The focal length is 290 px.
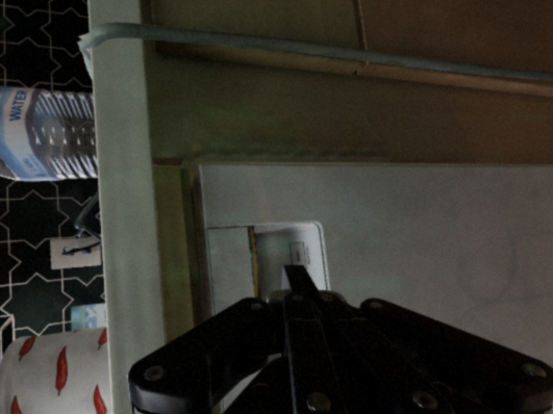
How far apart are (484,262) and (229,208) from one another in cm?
28.4

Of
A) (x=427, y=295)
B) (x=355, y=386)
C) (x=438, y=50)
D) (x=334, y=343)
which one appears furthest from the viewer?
(x=438, y=50)

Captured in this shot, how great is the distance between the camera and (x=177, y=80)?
264mm

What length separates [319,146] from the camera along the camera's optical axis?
0.306 m

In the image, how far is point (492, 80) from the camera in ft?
1.317

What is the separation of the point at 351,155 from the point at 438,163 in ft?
0.389

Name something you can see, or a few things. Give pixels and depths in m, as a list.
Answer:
- large clear water bottle (11, 136): 0.432 m
- utensil crock (40, 376): 0.334 m

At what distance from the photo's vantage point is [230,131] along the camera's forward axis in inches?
10.73

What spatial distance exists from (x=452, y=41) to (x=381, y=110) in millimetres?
126

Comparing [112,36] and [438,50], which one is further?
[438,50]

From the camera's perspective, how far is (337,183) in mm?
286

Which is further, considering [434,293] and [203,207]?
[434,293]

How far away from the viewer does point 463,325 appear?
1.002ft

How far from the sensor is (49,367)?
34.3cm

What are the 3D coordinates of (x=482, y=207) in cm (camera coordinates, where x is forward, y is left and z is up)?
(35.2, -22.4, -0.4)

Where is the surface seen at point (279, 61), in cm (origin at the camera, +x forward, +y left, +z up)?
(30.1, 0.0, 13.6)

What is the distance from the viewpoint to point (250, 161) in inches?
10.76

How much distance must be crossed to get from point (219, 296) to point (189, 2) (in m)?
0.248
